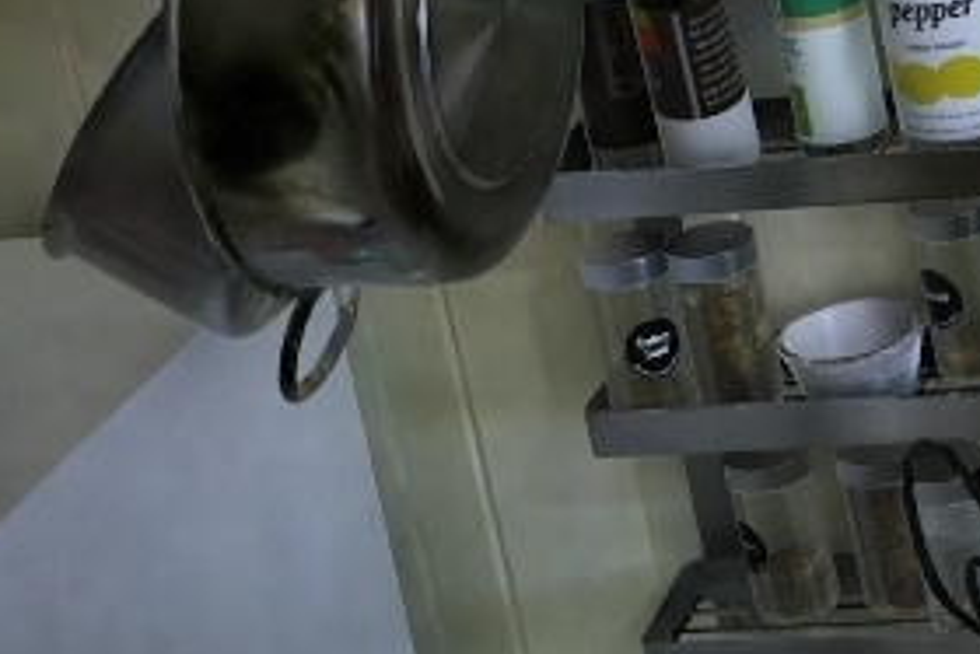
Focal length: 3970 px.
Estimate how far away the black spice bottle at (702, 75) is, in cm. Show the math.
Actual span ≈ 4.5 cm
Opposite edges: (647, 88), (741, 67)
Span in the image = √((741 - 647)² + (88 - 67)²) = 96 px
Distance = focal length · actual span / span in the image = 3970 · 4.5 / 96 = 186.1 cm
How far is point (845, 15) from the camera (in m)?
1.867
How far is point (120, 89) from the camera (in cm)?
167.1
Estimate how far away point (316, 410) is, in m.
1.947
